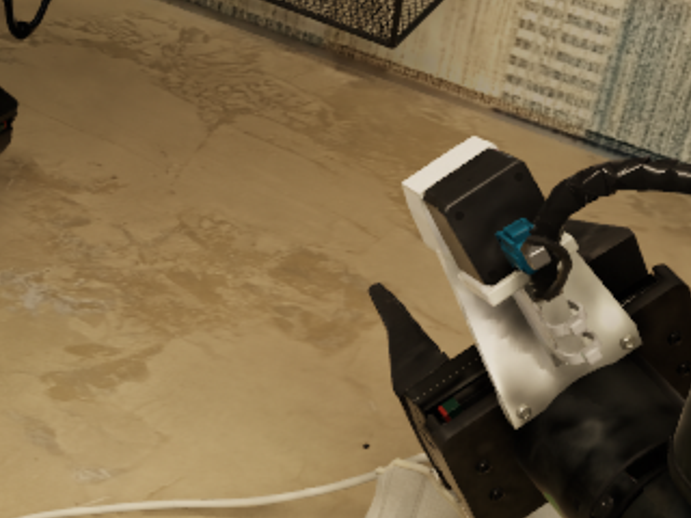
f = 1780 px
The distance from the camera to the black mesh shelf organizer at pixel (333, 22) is one hundred twelve centimetres.
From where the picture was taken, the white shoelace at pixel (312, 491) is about eighty-four centimetres away.
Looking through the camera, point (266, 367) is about ninety-six centimetres away.
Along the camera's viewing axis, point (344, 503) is eighty-eight centimetres out.
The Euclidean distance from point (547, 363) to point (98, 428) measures thirty-seven centimetres.
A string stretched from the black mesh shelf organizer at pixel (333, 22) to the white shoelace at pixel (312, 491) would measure thirty-eight centimetres.
